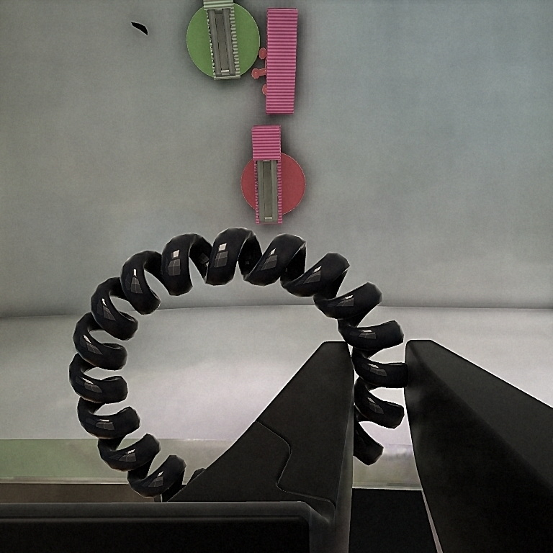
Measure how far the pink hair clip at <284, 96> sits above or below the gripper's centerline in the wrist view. up by 1.3 inches
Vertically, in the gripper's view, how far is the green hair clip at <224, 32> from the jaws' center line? up by 2.1 inches
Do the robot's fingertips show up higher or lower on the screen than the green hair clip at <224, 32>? lower
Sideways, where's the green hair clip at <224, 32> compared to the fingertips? left by 1.5 inches
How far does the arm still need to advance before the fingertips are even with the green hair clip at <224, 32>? 5.4 inches
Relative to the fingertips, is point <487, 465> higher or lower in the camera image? lower
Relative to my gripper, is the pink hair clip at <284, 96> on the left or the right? left
